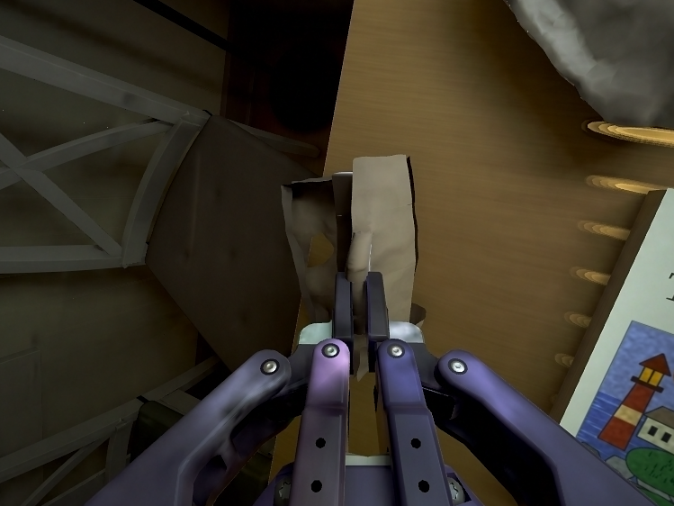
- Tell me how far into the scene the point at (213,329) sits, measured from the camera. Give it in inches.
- About 26.4 in.
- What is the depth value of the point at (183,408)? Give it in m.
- About 0.860 m.
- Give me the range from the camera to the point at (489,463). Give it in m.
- It's about 0.099 m away.
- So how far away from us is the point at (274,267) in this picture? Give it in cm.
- 58.9 cm, roughly.
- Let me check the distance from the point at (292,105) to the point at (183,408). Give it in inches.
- That's roughly 35.6 in.
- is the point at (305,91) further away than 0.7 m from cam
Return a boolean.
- True
